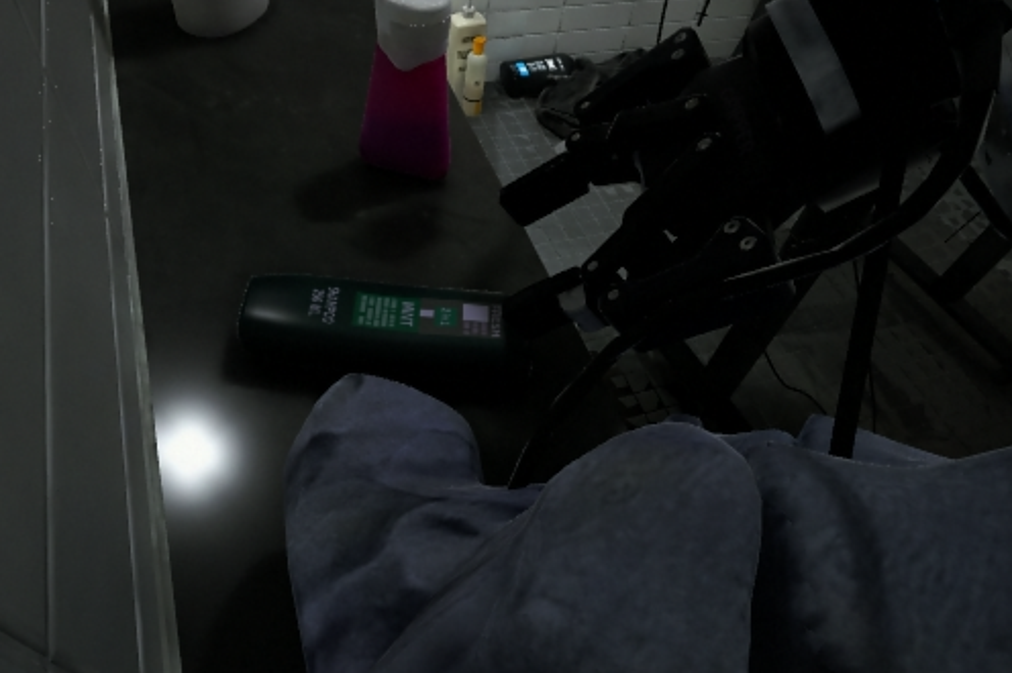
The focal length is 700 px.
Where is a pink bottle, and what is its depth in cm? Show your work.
Location: (411, 86)
Edges: (371, 74), (446, 75)
Apparent size = sqrt((446 - 371)^2 + (75 - 74)^2) = 75 px
True size ≈ 4.0 cm
Distance = focal length * true size / apparent size = 700 * 4.0 / 75 = 37.3 cm
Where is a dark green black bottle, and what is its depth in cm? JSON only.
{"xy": [447, 349], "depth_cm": 32.3}
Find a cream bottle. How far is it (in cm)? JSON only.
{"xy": [474, 58], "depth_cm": 181.8}
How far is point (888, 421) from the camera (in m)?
1.53
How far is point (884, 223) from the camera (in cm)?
14.6
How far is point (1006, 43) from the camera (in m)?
0.19
